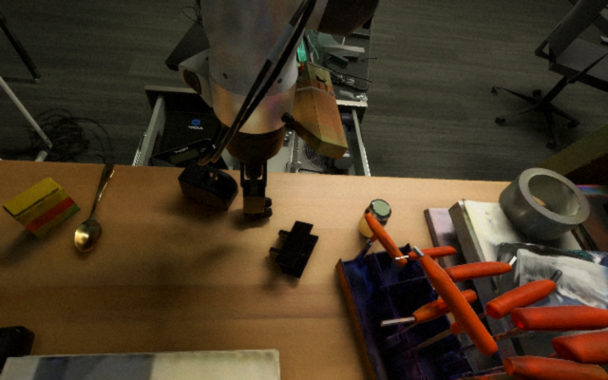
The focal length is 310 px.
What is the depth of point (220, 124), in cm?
35.7
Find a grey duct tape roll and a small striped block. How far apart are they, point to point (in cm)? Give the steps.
Grey duct tape roll: at (573, 212), depth ≈ 47.5 cm
Small striped block: at (74, 209), depth ≈ 47.7 cm
Difference in the image plane ≈ 76.1 cm
Depth difference = 47.7 − 47.5 = 0.2 cm
Total distance = √(difference in the image plane² + depth difference²) = √(76.1² + 0.2²) = 76.1 cm
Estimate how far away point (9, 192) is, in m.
0.49
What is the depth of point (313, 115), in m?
0.34
